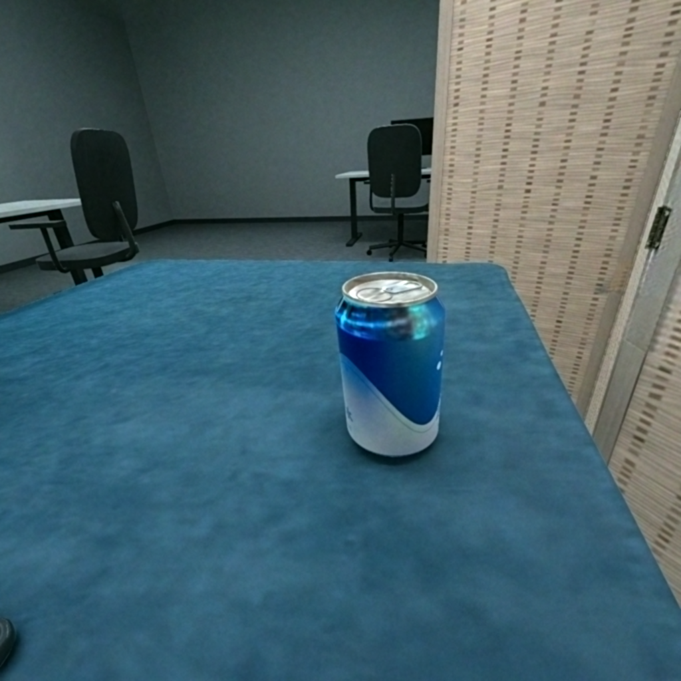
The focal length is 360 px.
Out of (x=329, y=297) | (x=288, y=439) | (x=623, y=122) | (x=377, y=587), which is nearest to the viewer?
(x=377, y=587)

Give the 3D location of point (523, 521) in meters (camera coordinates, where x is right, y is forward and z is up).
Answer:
(0.100, 0.199, -0.099)

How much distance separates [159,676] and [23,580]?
96 mm

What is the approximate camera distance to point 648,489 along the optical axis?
1.695 ft

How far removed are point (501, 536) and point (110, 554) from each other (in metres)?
0.21

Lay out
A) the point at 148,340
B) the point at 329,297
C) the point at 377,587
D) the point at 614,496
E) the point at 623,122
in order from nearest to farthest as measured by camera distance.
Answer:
the point at 377,587, the point at 614,496, the point at 148,340, the point at 329,297, the point at 623,122

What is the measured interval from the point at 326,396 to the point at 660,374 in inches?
17.80

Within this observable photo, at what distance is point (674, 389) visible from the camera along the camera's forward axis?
0.46 m

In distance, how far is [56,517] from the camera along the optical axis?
21.7 centimetres

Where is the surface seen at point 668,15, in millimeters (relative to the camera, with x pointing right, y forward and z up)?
(611, 674, 604)

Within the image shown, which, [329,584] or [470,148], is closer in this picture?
[329,584]

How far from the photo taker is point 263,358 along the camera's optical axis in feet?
1.24

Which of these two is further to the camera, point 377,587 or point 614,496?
point 614,496

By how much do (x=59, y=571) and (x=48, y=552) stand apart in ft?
0.06

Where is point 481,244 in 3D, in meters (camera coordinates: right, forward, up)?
(0.399, 1.022, 0.271)

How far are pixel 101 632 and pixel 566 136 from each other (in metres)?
1.09

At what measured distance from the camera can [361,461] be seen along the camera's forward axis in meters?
0.24

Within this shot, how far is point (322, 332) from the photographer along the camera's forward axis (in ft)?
1.39

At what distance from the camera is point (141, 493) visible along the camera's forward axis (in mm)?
229

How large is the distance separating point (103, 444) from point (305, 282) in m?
0.39

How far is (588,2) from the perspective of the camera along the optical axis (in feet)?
2.37

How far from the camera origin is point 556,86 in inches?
31.50
